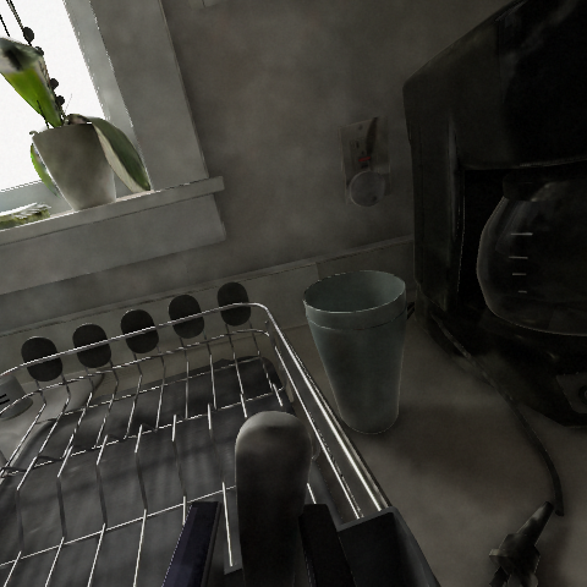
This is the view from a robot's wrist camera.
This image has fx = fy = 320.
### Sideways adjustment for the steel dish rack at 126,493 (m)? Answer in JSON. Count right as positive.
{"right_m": -0.118}

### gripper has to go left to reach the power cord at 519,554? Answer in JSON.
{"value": false}

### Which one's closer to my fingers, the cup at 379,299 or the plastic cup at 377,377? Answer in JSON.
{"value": "plastic cup"}

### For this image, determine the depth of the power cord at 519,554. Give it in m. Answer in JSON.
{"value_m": 0.187}

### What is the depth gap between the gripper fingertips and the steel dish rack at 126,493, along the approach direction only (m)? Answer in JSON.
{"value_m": 0.234}

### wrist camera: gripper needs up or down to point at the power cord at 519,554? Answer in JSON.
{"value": "down"}

